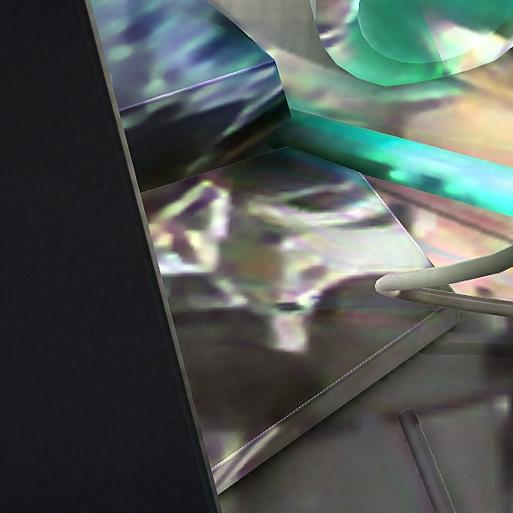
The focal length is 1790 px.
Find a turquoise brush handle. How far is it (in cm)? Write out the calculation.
Location: (366, 153)
Endpoints: (410, 187), (422, 143)
Span in pixels = √((422 - 410)² + (187 - 143)²) = 46 px
True span ≈ 1.3 cm
Depth = focal length × true span / span in pixels = 1790 × 1.3 / 46 = 50.6 cm
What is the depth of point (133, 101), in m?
0.485
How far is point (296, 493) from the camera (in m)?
0.444
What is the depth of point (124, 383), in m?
0.365
